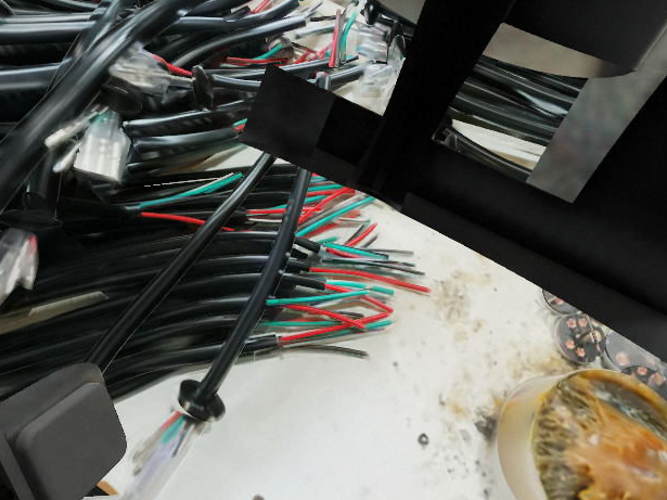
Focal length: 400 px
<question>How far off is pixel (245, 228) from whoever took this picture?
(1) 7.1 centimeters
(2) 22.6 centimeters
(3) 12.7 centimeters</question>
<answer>(2)</answer>
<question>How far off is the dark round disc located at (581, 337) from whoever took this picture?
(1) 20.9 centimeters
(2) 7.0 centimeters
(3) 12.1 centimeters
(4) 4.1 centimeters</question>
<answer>(1)</answer>
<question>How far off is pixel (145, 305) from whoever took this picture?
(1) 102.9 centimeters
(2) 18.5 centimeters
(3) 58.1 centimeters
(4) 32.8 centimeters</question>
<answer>(2)</answer>
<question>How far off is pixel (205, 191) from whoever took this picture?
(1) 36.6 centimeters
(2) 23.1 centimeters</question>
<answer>(2)</answer>
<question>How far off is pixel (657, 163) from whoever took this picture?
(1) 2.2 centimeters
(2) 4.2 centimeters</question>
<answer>(1)</answer>
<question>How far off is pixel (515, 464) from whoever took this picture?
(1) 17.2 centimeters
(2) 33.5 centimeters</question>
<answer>(1)</answer>
